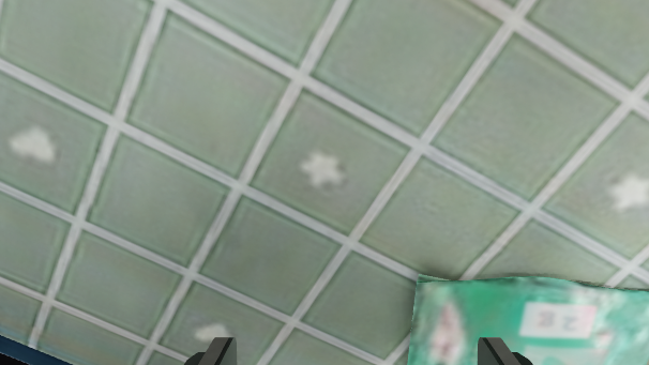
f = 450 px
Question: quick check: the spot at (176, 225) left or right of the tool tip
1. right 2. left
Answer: 2

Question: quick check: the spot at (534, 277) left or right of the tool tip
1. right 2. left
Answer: 1

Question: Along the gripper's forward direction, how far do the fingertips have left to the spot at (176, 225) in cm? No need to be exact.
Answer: 2 centimetres

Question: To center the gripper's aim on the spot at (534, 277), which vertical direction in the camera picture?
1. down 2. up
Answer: 2

